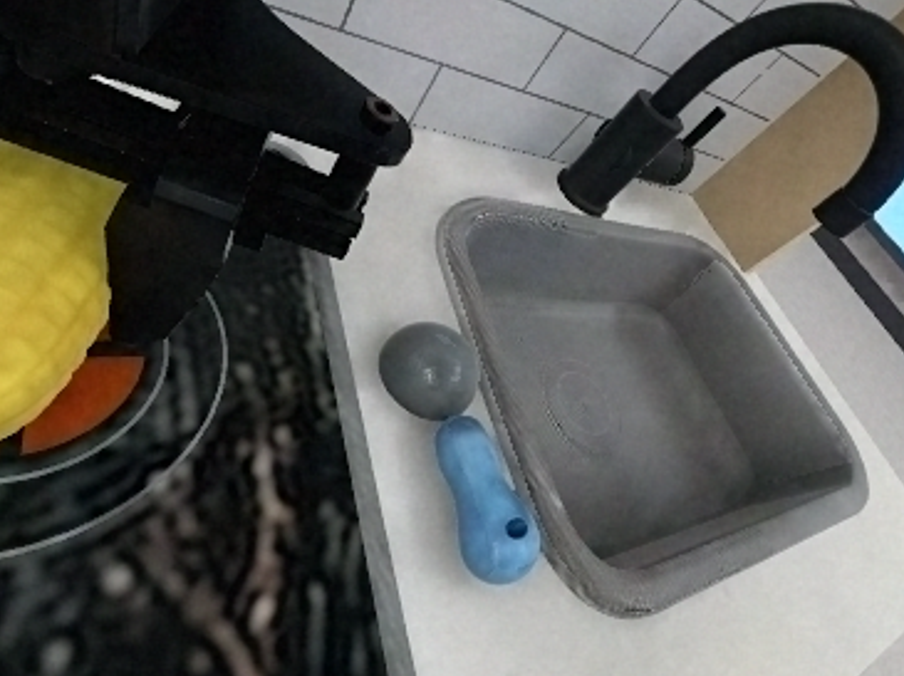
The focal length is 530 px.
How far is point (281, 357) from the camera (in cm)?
15.4
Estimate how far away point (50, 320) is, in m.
0.080
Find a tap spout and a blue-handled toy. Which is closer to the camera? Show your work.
Tap spout: at (902, 70), depth ~ 20.5 cm
Blue-handled toy: at (476, 484), depth ~ 14.9 cm
Compare the depths: 14.9 < 20.5
Closer: blue-handled toy
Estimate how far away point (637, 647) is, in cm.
16.2
